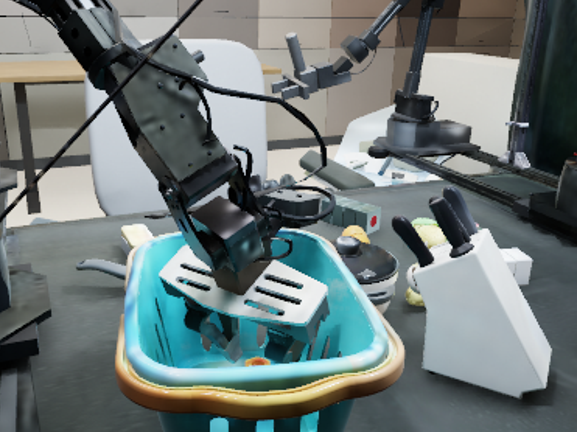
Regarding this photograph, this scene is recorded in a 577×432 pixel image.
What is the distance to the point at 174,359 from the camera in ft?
1.870

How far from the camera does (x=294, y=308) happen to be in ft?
1.514

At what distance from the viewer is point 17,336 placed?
563mm

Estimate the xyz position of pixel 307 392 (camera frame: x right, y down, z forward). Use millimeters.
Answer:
(11, 103, 349)

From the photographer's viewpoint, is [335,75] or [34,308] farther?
[335,75]

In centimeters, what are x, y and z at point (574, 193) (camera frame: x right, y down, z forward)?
(44.0, -3.5, 93.4)

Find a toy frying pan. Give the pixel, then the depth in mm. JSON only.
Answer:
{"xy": [90, 266], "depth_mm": 709}

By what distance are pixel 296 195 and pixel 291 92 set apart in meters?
0.726

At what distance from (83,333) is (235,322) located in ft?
0.619

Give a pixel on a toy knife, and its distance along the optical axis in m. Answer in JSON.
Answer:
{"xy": [408, 233], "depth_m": 0.558}

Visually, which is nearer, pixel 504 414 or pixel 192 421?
pixel 192 421

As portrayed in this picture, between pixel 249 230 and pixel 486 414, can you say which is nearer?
pixel 249 230

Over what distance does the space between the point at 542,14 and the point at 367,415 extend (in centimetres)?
98.0

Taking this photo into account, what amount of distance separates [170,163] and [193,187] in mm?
22

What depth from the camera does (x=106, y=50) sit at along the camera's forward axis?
40.2 centimetres

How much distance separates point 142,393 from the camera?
0.348 m

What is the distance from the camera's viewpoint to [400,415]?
53.1 centimetres

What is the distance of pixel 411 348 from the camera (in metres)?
0.633

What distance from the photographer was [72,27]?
1.333 ft
